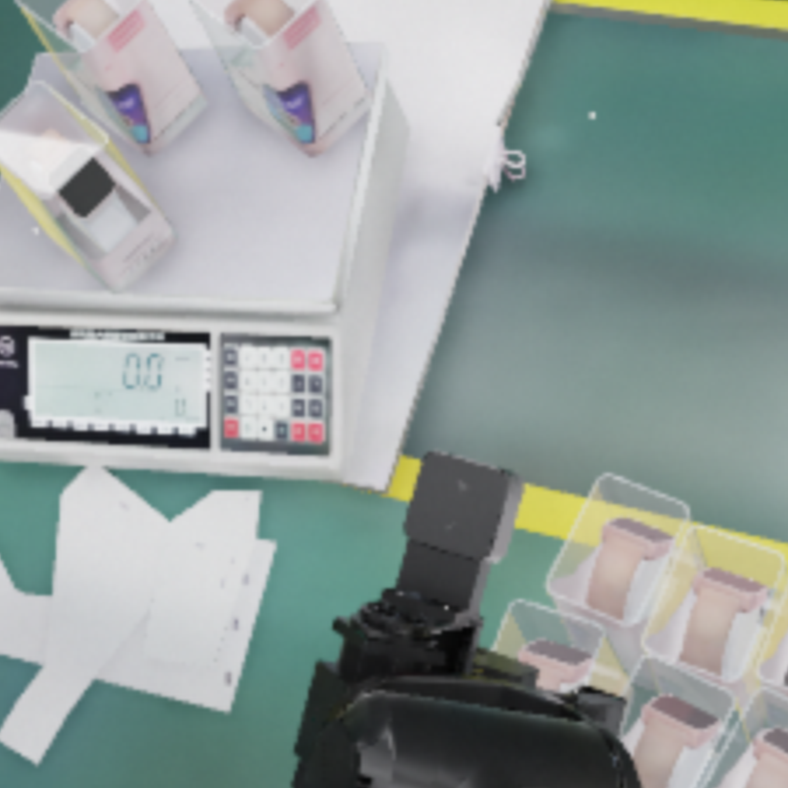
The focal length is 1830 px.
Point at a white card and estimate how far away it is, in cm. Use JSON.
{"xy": [187, 555], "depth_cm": 133.9}
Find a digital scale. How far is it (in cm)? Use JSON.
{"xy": [187, 386], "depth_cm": 133.6}
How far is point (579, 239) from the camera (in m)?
1.39
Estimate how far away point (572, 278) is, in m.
1.38
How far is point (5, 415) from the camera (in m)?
1.39
